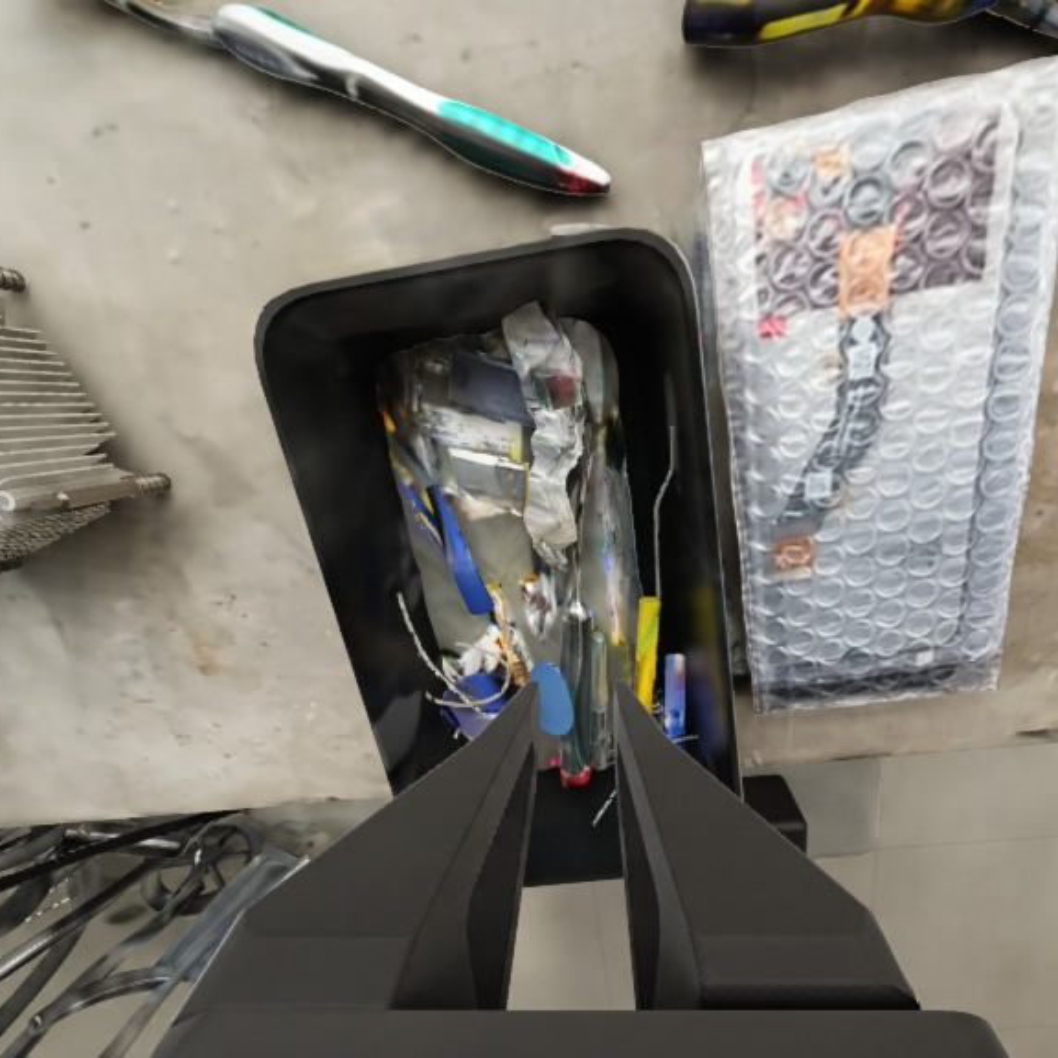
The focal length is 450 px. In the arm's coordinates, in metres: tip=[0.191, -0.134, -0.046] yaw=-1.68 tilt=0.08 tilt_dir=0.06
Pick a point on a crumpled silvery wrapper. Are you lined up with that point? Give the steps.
Crumpled silvery wrapper: at (564, 393)
Spot straight below the gripper: (582, 620)
Offset right in the image ≈ -0.005 m
Offset up in the image ≈ 0.079 m
Image right, in the arm's axes = (cos(yaw), sin(yaw)) = (cos(-1.68), sin(-1.68)) = (-0.109, -0.994)
Image up, in the arm's axes = (-sin(yaw), cos(yaw)) = (0.994, -0.109)
Move = offset right * image right + offset up * image up = -0.005 * (-0.109, -0.994) + 0.079 * (0.994, -0.109) = (0.079, -0.004) m
New position = tip + move = (0.191, -0.134) + (0.079, -0.004) = (0.270, -0.138) m
Distance to move = sqrt(0.079^2 + (-0.004)^2) = 0.079 m
Lined up (within 0.02 m)? 0.079 >= 0.02, so no
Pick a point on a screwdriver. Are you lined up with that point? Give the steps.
Screwdriver: at (575, 676)
Spot straight below the gripper: (582, 620)
Offset right in the image ≈ -0.003 m
Offset up in the image ≈ -0.021 m
Image right, in the arm's axes = (cos(yaw), sin(yaw)) = (cos(-1.68), sin(-1.68)) = (-0.109, -0.994)
Image up, in the arm's axes = (-sin(yaw), cos(yaw)) = (0.994, -0.109)
Move = offset right * image right + offset up * image up = -0.003 * (-0.109, -0.994) + (-0.021) * (0.994, -0.109) = (-0.021, 0.005) m
New position = tip + move = (0.191, -0.134) + (-0.021, 0.005) = (0.170, -0.129) m
Distance to move = sqrt((-0.021)^2 + 0.005^2) = 0.022 m
Lined up (within 0.02 m)? 0.022 >= 0.02, so no
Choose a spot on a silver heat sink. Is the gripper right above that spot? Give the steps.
Silver heat sink: at (0, 443)
Spot straight below the gripper: (582, 620)
Offset right in the image ≈ -0.165 m
Offset up in the image ≈ 0.065 m
Image right, in the arm's axes = (cos(yaw), sin(yaw)) = (cos(-1.68), sin(-1.68)) = (-0.109, -0.994)
Image up, in the arm's axes = (-sin(yaw), cos(yaw)) = (0.994, -0.109)
Move = offset right * image right + offset up * image up = -0.165 * (-0.109, -0.994) + 0.065 * (0.994, -0.109) = (0.083, 0.157) m
New position = tip + move = (0.191, -0.134) + (0.083, 0.157) = (0.274, 0.023) m
Distance to move = sqrt(0.083^2 + 0.157^2) = 0.178 m
Lined up (within 0.02 m)? 0.178 >= 0.02, so no
